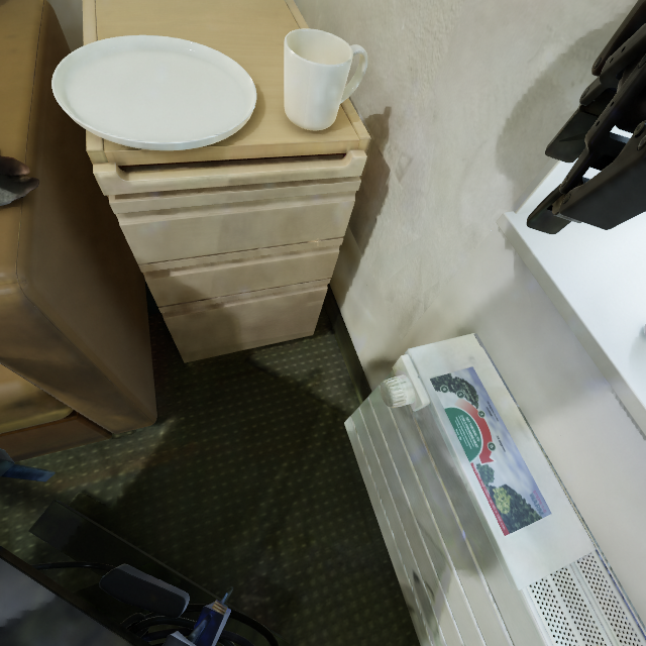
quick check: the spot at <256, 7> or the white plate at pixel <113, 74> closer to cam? The white plate at pixel <113, 74>
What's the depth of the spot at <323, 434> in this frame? 103.4 centimeters
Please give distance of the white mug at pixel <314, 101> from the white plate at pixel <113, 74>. 29.7 centimeters
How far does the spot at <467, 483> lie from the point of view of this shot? 44.2 centimeters
